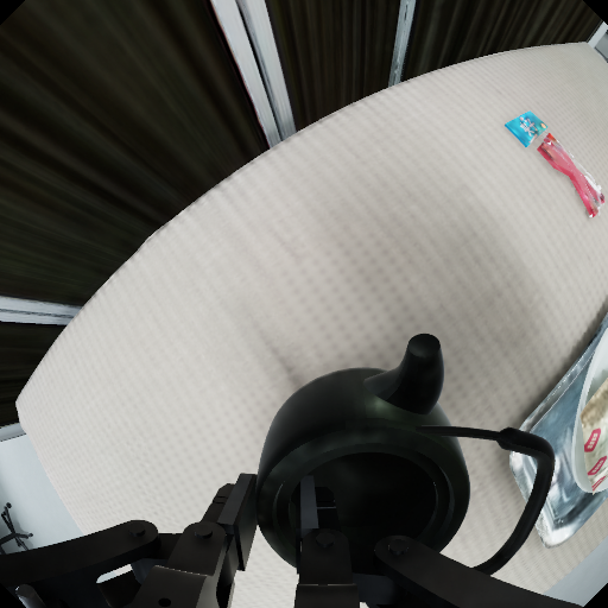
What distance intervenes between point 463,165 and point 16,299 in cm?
66.7

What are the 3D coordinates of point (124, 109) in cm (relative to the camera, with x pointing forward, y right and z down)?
(23.1, -21.1, -22.8)

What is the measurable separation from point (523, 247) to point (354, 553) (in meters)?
0.232

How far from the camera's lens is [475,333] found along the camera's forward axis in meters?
0.178

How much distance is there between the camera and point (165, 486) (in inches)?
7.68

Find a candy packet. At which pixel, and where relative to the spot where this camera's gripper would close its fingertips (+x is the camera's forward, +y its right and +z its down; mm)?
(593, 203), offset (68, 291, -174)

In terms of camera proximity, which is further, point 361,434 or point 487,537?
point 487,537

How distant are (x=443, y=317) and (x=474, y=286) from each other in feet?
0.113

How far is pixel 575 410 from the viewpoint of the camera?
156 mm

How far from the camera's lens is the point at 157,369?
0.669 feet

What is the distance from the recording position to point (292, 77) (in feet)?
1.153

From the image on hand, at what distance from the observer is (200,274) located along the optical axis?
206 mm

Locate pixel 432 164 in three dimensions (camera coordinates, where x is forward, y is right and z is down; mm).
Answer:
(192, 103, -111)

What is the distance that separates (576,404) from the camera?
156 mm

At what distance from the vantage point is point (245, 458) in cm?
19.0

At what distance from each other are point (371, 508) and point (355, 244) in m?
0.170

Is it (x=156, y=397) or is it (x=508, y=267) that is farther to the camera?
(x=156, y=397)

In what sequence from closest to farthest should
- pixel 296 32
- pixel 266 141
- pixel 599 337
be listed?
pixel 599 337 < pixel 296 32 < pixel 266 141
